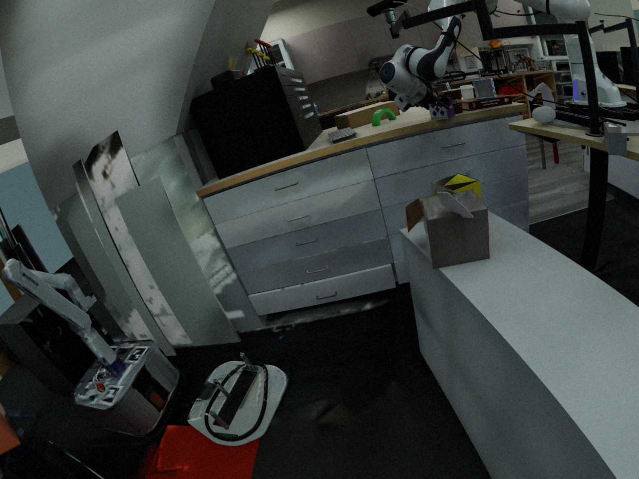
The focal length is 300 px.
Hey, which is nearer the camera, the carton at (465, 231) or the surface at (518, 123)? Reply in plain English. The carton at (465, 231) sits closer.
Hey, which is nearer the camera, the surface at (216, 361) or the dark red book at (487, 104)? Reply in plain English. The dark red book at (487, 104) sits closer.
Hey, which is nearer the camera, the surface at (565, 211) or the surface at (420, 427)? Reply in plain English. The surface at (420, 427) sits closer.
